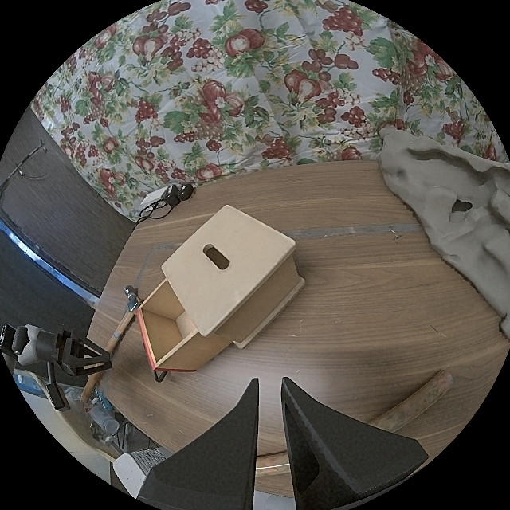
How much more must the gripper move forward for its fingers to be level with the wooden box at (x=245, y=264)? ~136 mm.
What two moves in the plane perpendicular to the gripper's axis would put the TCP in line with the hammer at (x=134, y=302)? 297 mm to the left, 61 mm down.
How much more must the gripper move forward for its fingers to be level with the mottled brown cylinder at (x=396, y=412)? ~31 mm.
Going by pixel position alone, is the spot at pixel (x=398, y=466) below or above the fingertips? Below.
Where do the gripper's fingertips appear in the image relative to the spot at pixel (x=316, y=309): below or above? Below.
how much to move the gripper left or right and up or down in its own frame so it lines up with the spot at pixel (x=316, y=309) 86 mm to the right, 23 mm down.
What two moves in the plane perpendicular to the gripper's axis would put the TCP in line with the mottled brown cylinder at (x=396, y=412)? 164 mm to the right, 123 mm down.
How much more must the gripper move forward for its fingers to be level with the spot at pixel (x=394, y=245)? ~192 mm.
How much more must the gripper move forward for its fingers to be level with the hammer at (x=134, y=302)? ~289 mm.
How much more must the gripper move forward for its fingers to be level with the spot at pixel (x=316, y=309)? ~181 mm.
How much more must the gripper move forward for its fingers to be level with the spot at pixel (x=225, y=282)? ~130 mm.
